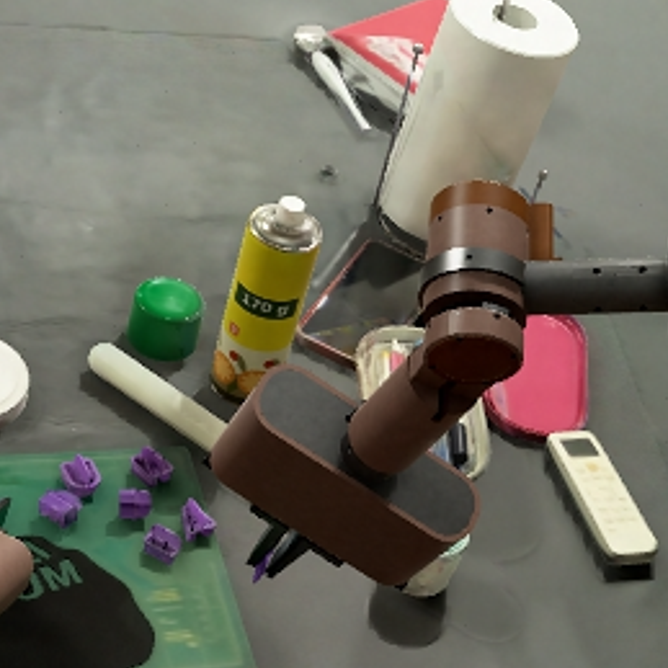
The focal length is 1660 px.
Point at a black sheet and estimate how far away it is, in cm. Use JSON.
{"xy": [29, 630], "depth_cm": 113.8}
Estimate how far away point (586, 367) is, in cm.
151.3
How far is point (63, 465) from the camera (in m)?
1.239
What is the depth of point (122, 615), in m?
1.171
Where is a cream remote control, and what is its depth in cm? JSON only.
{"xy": [584, 478], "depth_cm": 139.3}
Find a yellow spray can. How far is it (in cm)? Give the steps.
Pixel: (279, 292)
Edges: (230, 292), (301, 310)
Apparent size = √((301 − 230)² + (310 − 292)²) = 73 px
True size ≈ 5.7 cm
Depth = focal length × true size / apparent size = 1660 × 5.7 / 73 = 129.6 cm
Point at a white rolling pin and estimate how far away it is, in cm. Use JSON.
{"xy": [153, 398], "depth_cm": 130.8}
